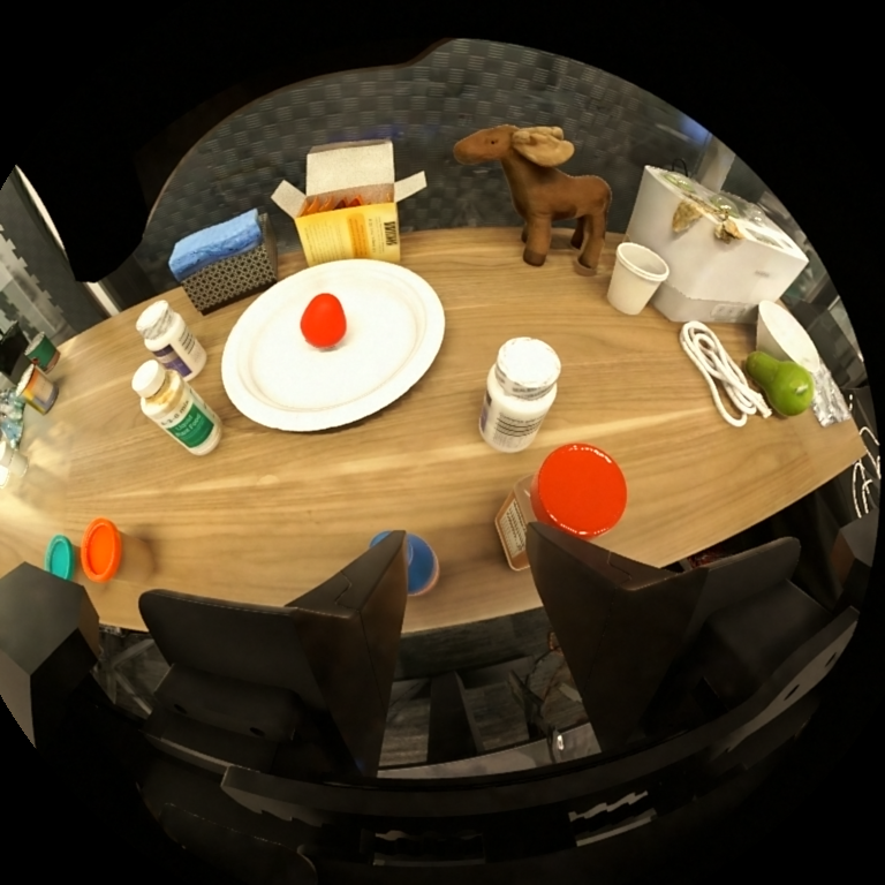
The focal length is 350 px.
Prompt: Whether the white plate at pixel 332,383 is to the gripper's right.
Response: no

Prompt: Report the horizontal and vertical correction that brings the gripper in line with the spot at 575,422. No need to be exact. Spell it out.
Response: right by four inches, up by zero inches

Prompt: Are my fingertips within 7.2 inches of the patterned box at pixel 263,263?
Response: no

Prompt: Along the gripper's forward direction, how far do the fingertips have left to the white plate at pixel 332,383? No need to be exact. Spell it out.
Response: eight inches

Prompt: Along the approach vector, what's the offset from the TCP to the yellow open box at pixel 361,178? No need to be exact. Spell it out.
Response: twelve inches

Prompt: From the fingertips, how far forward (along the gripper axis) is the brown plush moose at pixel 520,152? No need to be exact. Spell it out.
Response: nine inches

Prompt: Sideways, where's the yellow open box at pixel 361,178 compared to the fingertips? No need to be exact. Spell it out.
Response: left by four inches

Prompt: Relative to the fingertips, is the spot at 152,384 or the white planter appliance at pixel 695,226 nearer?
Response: the spot at 152,384

